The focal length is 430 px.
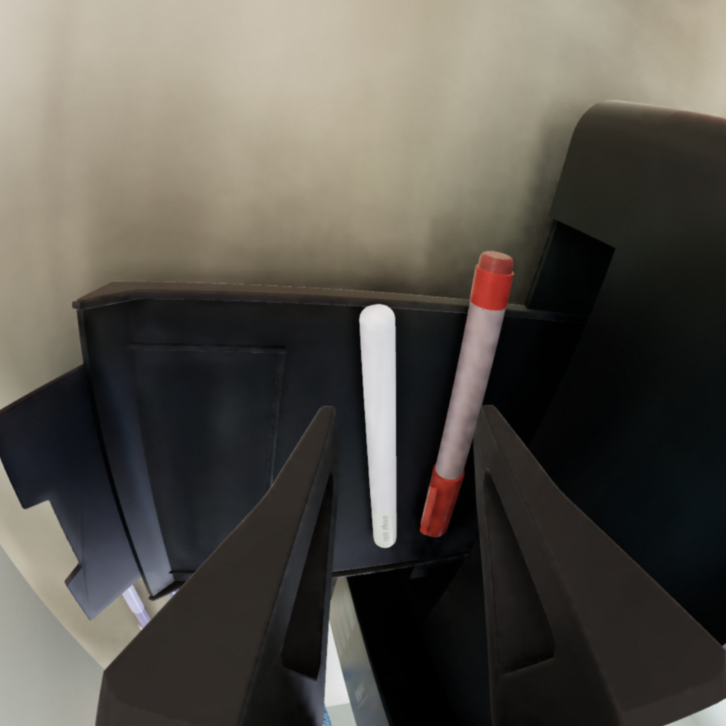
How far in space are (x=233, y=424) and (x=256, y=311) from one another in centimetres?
4.7

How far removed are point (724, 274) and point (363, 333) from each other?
108 millimetres

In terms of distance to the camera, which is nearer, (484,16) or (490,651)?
(490,651)

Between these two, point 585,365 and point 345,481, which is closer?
point 585,365

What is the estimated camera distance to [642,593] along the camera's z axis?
43 millimetres

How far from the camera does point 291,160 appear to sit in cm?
13.6

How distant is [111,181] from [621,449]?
0.188m

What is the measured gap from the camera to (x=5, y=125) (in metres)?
0.096

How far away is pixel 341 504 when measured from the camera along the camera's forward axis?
0.634 ft

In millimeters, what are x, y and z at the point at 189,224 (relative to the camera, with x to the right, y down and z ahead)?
(-62, -49, 138)

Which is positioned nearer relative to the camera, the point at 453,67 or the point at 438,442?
the point at 453,67

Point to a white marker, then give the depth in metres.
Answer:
(384, 441), 0.161 metres

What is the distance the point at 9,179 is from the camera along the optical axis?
0.351ft

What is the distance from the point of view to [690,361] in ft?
0.286

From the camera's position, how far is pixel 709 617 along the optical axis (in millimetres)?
69

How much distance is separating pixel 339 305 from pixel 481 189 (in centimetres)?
7.9

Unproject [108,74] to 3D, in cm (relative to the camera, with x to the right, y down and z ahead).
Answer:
(-8.7, -9.5, 10.1)

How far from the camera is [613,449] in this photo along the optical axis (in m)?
0.112
